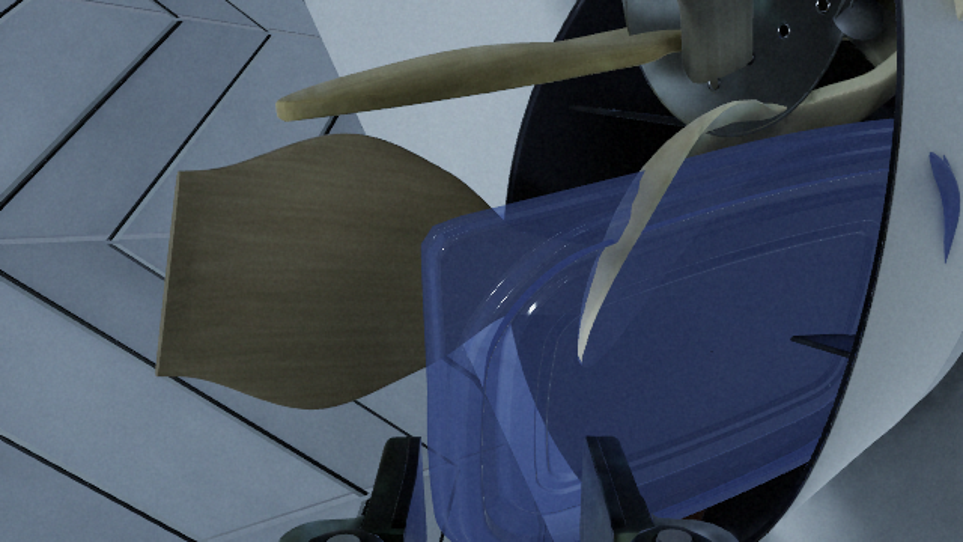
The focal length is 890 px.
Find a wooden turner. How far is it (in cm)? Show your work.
Position in the image: (303, 270)
Edges: (308, 409), (339, 134)
Size in the image = √((339 - 308)² + (409 - 134)²) = 277 px
Real size ≈ 6.5 cm
Distance = focal length · real size / size in the image = 890 · 6.5 / 277 = 20.9 cm
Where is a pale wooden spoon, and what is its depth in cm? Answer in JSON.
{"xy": [485, 73], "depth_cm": 14.7}
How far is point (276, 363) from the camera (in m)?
0.203
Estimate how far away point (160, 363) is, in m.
0.183
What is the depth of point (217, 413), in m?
0.400
